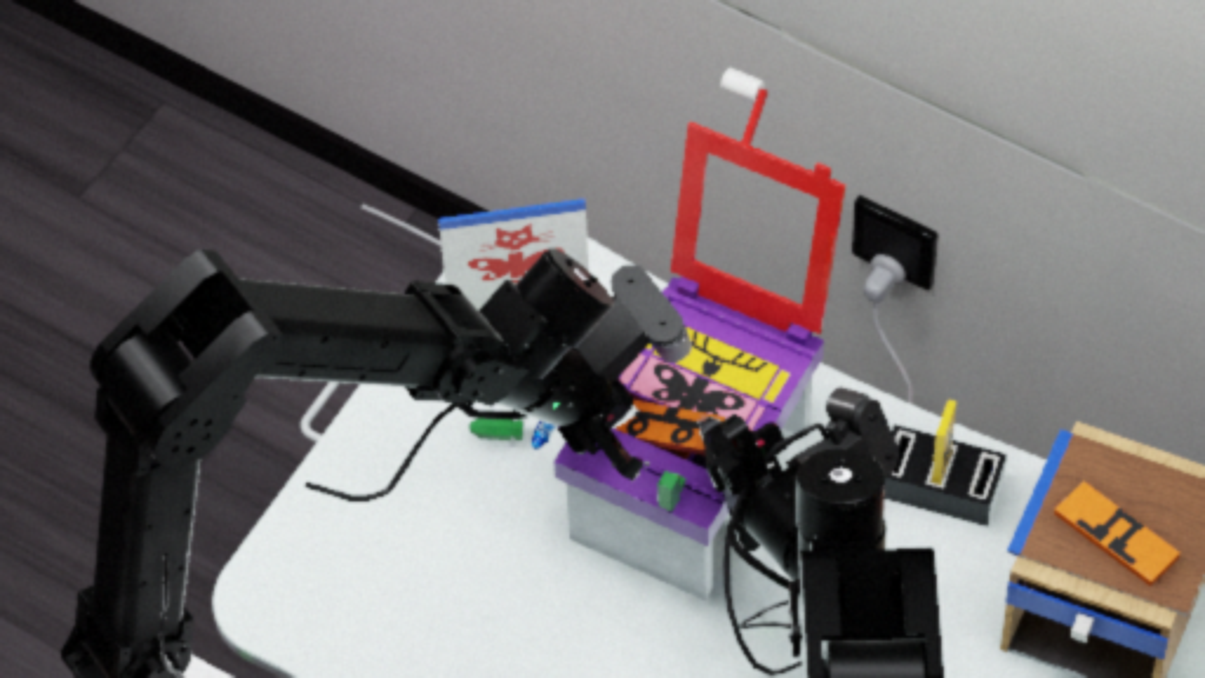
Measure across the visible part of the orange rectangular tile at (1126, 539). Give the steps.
Real size ≈ 9.3 cm
Endpoints: (1068, 496), (1167, 570)
Size in pixels = sqrt((1167 - 1068)^2 + (570 - 496)^2) = 124 px
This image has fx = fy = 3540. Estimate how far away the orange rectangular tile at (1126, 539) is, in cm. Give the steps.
Distance = focal length * real size / size in pixels = 3540 * 9.3 / 124 = 265.5 cm
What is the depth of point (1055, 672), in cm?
269.7
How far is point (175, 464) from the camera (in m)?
2.31
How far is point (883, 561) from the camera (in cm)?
224.6
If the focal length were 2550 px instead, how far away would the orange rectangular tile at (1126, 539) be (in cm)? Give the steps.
Distance = focal length * real size / size in pixels = 2550 * 9.3 / 124 = 191.2 cm
